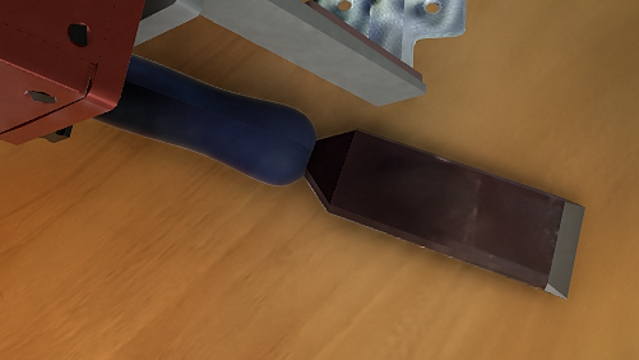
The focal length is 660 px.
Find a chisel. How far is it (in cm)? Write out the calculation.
Pixel: (388, 203)
Opposite edges: (327, 211), (357, 127)
Span in pixels = sqrt((357 - 327)^2 + (211 - 127)^2) = 89 px
True span ≈ 3.7 cm
Distance = focal length * true span / span in pixels = 660 * 3.7 / 89 = 27.4 cm
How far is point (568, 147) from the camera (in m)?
0.28
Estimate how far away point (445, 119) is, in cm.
29.2
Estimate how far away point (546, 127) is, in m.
0.29
